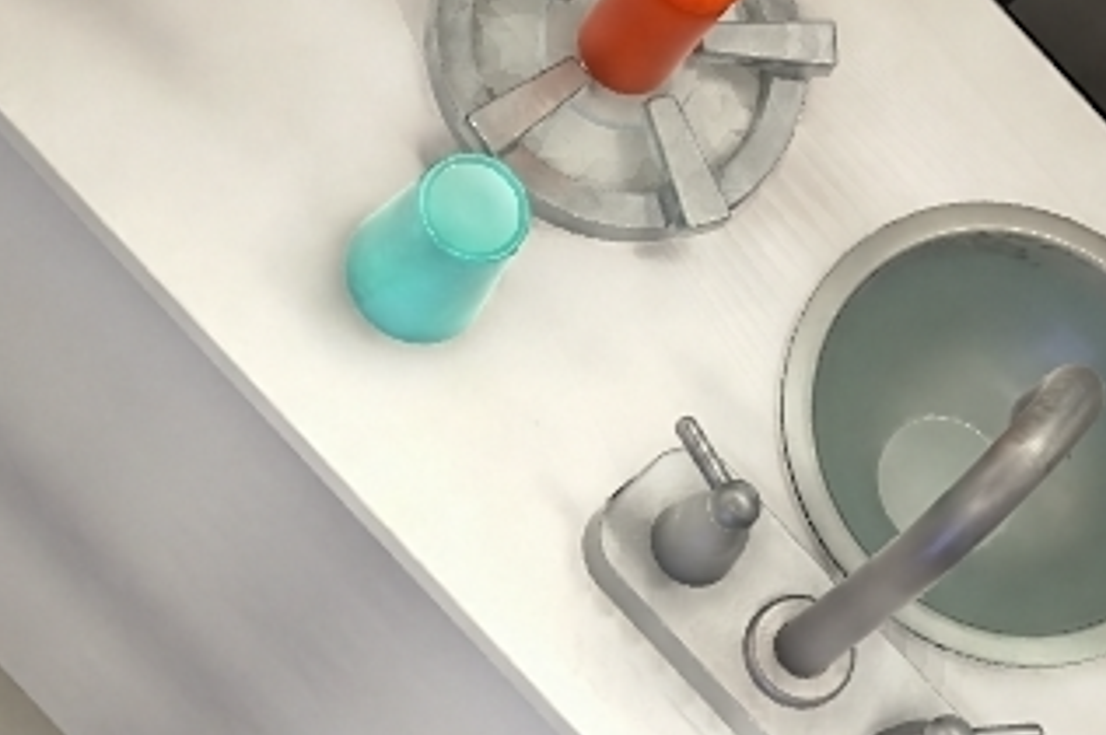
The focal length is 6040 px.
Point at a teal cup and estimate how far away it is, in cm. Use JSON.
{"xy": [400, 264], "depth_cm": 194.1}
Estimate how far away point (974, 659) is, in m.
2.019
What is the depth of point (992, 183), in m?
2.072
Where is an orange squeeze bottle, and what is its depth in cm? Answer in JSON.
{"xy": [628, 36], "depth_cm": 197.6}
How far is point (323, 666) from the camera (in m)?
2.092
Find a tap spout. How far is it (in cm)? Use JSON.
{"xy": [918, 554], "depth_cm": 187.1}
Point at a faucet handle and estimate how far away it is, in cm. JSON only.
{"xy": [701, 519], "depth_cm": 194.6}
